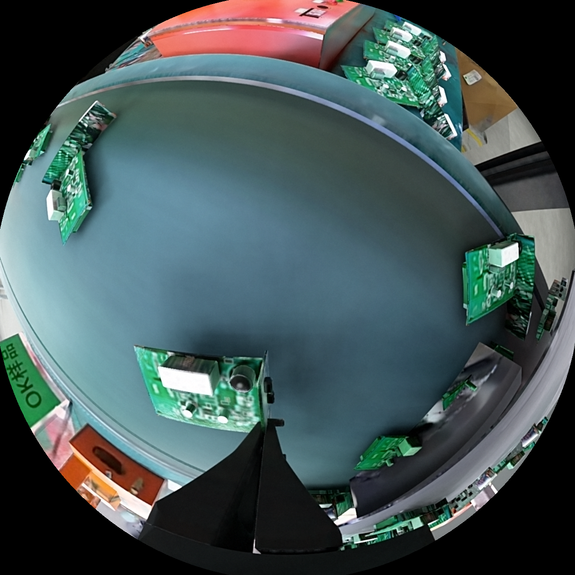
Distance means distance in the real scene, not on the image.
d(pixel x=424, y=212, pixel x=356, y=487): 27.9 centimeters.
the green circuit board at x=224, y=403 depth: 10.1 centimeters.
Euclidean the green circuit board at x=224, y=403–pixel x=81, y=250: 18.6 centimeters.
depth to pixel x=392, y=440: 13.0 centimeters.
